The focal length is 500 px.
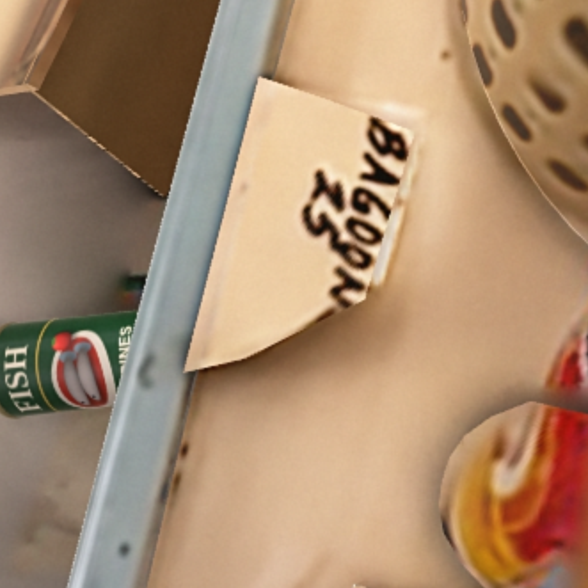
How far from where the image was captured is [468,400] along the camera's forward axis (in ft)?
0.473

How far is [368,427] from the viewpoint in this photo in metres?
0.145

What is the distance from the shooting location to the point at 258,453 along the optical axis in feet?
0.480

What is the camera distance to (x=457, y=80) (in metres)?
0.150

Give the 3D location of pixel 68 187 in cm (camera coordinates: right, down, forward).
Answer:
(-13.7, -6.6, 32.6)

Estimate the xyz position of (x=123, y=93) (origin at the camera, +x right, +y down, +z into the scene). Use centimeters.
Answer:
(-7.3, -8.7, 22.8)

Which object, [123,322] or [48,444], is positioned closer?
[123,322]

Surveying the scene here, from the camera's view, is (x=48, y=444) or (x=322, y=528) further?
(x=48, y=444)

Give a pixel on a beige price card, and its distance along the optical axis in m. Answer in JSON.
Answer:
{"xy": [285, 194], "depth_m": 0.146}

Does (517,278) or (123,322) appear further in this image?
(123,322)

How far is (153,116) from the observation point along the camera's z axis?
261 millimetres

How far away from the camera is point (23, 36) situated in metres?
0.188

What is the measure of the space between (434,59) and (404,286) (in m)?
0.071

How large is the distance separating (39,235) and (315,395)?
24.9cm

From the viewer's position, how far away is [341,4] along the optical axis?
0.152 metres

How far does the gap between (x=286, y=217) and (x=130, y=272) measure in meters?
0.201

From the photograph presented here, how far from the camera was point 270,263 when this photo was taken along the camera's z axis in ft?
0.476

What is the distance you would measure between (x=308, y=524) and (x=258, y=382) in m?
0.043
